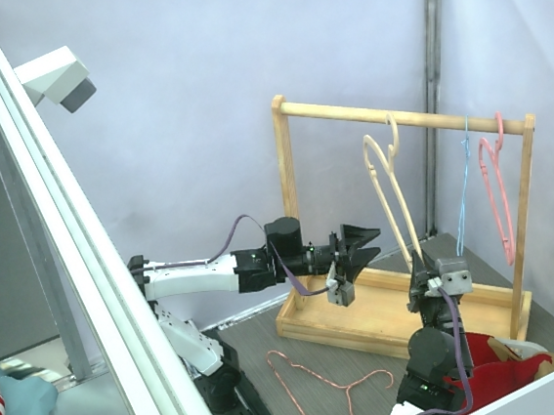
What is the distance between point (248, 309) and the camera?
2.07 m

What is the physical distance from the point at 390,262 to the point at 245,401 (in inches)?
22.99

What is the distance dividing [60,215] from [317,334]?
1.29m

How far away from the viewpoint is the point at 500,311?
1902 mm

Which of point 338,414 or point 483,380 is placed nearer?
point 483,380

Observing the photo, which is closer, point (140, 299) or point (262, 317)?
point (140, 299)

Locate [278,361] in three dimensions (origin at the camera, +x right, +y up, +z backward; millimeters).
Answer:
(5, -365, -1852)

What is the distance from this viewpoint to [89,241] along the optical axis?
63.1 cm

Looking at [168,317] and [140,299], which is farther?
[168,317]

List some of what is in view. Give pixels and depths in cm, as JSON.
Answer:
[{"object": "thick pink hanger", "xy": [510, 260], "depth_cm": 145.3}, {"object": "beige hanger", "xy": [371, 143], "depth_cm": 147.5}, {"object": "white basket", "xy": [535, 348], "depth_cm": 165.7}]

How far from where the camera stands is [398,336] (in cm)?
187.3

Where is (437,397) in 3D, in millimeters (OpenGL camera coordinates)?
(227, -270, -1108)

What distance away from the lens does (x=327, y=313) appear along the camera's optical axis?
1964mm

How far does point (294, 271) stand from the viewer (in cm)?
153.0

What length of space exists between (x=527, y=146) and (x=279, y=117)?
20.07 inches

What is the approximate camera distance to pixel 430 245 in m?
2.15

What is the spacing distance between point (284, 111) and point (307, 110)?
0.05m

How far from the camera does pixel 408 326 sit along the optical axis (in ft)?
6.22
